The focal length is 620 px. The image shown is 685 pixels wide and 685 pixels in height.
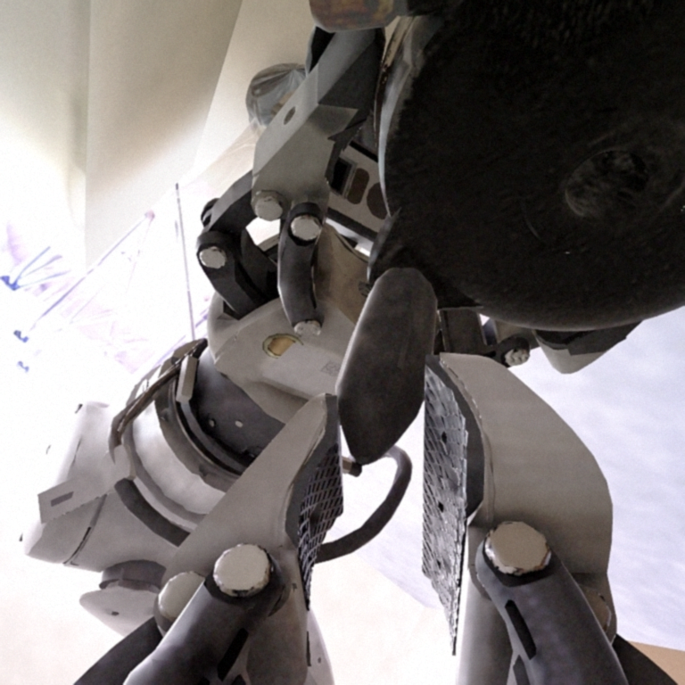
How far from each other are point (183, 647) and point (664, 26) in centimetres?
12.0

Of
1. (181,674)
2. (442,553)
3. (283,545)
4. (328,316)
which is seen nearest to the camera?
(181,674)

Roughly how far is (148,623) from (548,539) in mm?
60

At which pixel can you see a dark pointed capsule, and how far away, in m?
[378,408], 0.119 m

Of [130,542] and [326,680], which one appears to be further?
[326,680]

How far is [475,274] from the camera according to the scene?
5.69 inches

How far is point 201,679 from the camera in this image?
0.230 feet

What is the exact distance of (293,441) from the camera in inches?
4.42

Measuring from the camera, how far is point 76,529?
26.3 cm

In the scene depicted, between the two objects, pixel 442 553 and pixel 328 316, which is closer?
pixel 442 553

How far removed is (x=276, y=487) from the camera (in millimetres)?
104

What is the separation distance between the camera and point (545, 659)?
0.220 ft

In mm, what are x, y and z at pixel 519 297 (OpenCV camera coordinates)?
(42, -11, 148)

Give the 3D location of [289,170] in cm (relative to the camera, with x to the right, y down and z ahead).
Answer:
(-1.3, -4.4, 15.7)

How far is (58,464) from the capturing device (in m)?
0.271

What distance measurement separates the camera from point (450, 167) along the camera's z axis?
0.126m

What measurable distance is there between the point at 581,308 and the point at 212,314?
0.375ft
